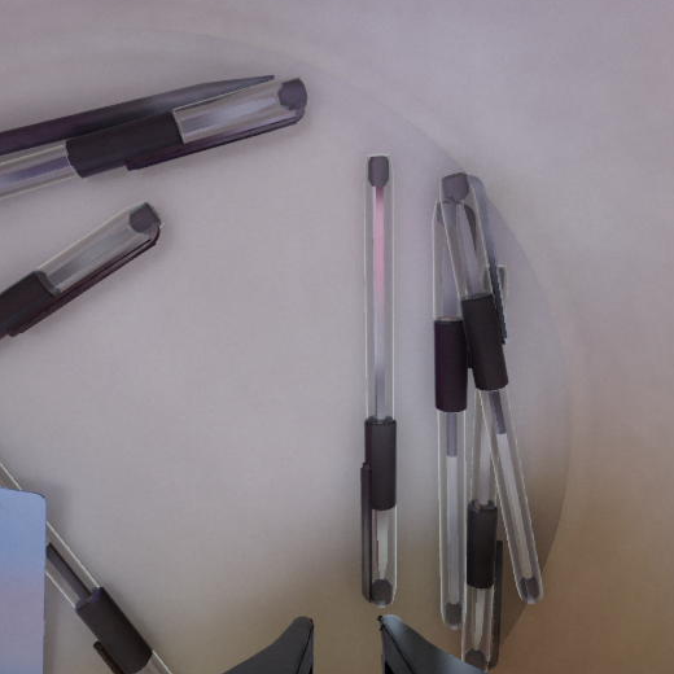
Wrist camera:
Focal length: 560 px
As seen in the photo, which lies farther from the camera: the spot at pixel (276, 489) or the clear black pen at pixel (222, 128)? The spot at pixel (276, 489)
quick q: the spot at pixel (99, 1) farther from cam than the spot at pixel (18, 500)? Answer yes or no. No
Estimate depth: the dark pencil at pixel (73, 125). Approximately 6.0 inches
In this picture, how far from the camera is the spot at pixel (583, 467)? Approximately 7.6 inches
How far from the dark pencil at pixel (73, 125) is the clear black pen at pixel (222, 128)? Approximately 1.6 inches
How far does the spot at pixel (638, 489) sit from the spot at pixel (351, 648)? Approximately 4.6 inches
